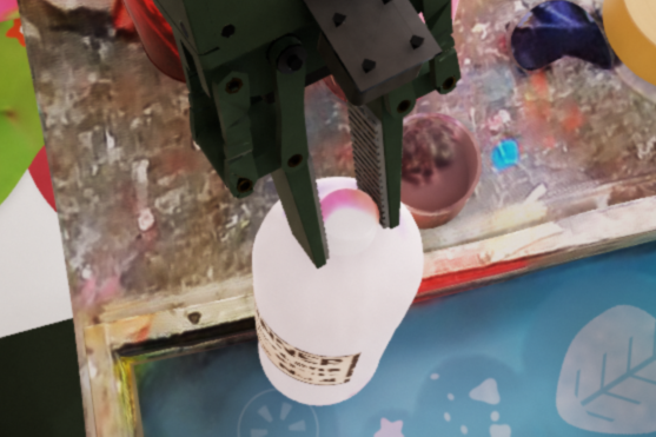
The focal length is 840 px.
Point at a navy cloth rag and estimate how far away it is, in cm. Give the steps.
Location: (541, 31)
Opposite edges: (511, 35), (602, 34)
Apparent size = √((602 − 511)² + (35 − 34)²) = 91 px
Actual size ≈ 7.6 cm
Distance = focal length × actual size / apparent size = 840 × 7.6 / 91 = 70.2 cm
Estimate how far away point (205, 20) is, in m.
0.231
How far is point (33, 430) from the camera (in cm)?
91.7
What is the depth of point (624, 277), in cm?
64.5
